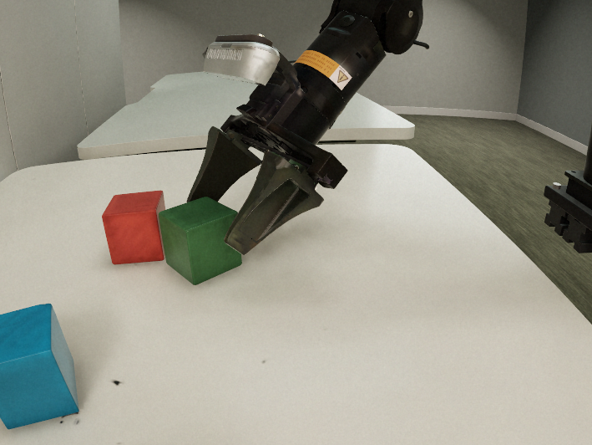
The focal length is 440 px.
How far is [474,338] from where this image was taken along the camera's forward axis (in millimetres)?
276

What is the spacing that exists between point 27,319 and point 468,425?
0.855 feet

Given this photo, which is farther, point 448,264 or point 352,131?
point 352,131

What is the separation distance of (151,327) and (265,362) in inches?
3.55

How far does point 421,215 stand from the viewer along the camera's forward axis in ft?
1.515

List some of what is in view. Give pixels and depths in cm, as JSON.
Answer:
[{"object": "blue cube", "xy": [34, 369], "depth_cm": 19.5}, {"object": "red cube", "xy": [144, 244], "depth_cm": 36.7}, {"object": "green cube", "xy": [198, 248], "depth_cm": 33.1}]

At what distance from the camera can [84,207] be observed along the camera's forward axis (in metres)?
0.496

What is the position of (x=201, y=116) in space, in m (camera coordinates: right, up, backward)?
(-0.216, 0.244, -0.968)

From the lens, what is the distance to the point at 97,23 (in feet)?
3.680

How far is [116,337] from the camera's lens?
0.922 ft

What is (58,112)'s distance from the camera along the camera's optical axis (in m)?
0.912

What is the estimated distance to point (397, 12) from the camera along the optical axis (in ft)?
1.067

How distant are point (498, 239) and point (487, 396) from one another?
0.731 ft

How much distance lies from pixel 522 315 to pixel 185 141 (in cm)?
67.2

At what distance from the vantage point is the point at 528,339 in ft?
0.890

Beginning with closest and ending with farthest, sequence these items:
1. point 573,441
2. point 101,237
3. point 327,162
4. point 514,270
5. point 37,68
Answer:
1. point 573,441
2. point 327,162
3. point 514,270
4. point 101,237
5. point 37,68

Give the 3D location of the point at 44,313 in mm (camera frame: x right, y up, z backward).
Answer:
(-149, -51, -224)

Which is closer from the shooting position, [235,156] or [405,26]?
[405,26]
